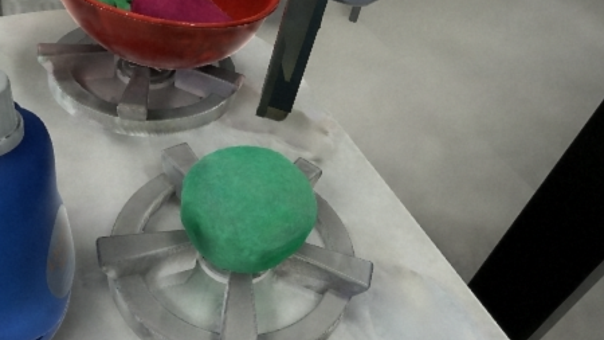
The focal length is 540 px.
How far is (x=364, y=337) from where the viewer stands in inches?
11.13

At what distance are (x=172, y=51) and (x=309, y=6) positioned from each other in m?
0.243

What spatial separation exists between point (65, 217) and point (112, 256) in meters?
0.032

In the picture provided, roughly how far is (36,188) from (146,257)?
81 millimetres

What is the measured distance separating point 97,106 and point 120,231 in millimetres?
102

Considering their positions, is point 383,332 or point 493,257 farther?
point 493,257

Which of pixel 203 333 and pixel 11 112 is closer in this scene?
pixel 11 112

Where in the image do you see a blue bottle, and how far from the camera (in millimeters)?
(7, 270), 191 millimeters

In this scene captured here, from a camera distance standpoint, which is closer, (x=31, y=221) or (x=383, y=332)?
(x=31, y=221)

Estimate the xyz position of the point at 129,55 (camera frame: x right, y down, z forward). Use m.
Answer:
(-0.110, -0.074, 0.339)

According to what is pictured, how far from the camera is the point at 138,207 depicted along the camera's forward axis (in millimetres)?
293

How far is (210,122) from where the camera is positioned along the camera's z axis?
0.373m

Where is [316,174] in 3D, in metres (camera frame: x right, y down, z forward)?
(0.009, 0.002, 0.326)

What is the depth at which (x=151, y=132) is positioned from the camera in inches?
13.74

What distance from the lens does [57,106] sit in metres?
0.351

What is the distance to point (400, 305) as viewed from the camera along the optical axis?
30.3 cm

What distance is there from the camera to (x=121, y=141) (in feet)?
1.121

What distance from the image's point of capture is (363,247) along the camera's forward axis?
0.326 meters
